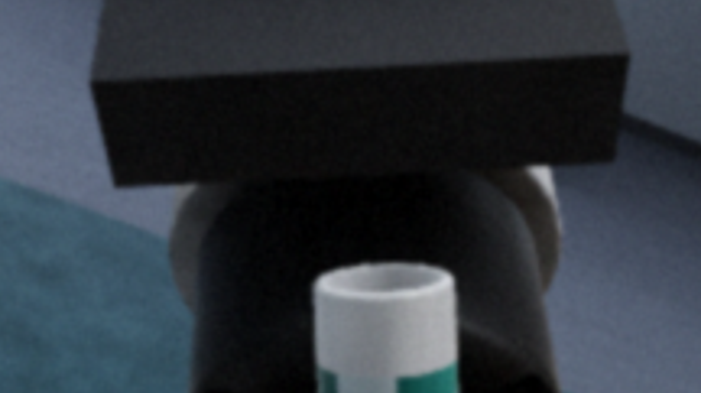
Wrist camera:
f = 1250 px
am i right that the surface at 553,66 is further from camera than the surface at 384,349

yep

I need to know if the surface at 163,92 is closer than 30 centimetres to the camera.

yep

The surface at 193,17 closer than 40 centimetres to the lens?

yep

